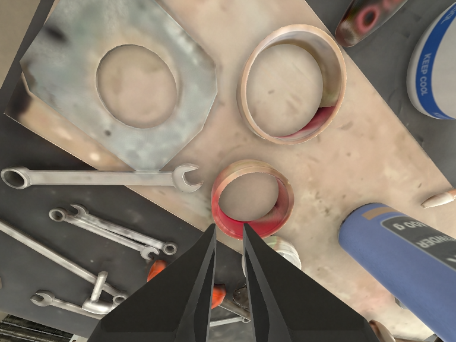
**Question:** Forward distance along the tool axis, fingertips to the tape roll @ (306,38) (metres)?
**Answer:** 0.066m

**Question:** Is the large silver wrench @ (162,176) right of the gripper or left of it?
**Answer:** left

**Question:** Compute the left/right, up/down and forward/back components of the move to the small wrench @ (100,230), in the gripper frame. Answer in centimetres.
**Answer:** left 13.6cm; down 4.7cm; forward 5.4cm

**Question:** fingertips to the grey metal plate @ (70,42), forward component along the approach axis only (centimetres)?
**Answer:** 6.0cm

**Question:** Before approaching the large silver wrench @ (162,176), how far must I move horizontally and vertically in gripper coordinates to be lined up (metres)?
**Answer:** left 0.061m; up 0.016m

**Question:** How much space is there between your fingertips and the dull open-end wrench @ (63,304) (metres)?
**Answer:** 0.262m

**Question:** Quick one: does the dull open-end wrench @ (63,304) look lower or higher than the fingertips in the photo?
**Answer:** lower

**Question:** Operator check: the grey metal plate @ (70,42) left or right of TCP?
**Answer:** left

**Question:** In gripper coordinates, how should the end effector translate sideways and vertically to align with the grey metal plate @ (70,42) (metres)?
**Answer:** left 0.116m; up 0.120m

